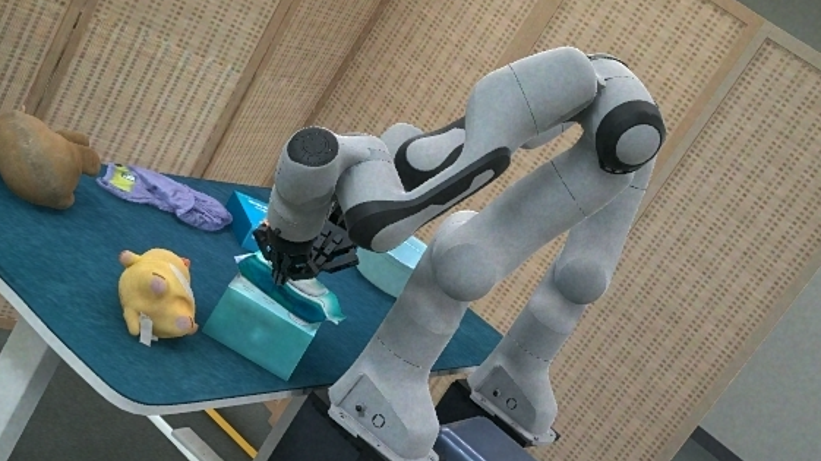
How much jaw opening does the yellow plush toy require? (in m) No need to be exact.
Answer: 0.1m
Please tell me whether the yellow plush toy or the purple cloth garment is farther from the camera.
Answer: The purple cloth garment
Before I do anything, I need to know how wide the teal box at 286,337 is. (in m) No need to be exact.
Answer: 0.1m
